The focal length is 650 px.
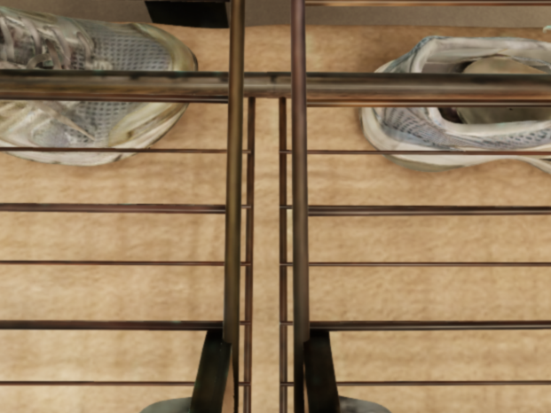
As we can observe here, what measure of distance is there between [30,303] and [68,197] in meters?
0.081

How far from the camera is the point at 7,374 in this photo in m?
0.461

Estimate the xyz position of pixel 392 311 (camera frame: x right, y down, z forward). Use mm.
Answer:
(85, 76, 473)

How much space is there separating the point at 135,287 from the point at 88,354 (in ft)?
0.186

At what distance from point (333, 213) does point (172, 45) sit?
31.6 centimetres

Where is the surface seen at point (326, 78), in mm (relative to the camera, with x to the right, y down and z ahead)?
(28, -69, 351)

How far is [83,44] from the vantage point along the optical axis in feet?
1.437

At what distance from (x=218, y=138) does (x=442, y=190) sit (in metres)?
0.173

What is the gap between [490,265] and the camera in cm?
33.9

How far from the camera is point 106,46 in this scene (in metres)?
0.448

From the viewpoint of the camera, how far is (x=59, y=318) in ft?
1.535

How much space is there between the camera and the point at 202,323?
165 mm

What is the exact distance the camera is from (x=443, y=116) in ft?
1.554

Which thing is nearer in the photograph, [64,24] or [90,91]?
[90,91]

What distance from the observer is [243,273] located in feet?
1.561

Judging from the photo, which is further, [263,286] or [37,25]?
[263,286]

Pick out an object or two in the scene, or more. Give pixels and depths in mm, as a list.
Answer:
- black shoe rack (99, 81): 348 mm

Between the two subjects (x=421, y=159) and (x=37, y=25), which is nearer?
(x=37, y=25)
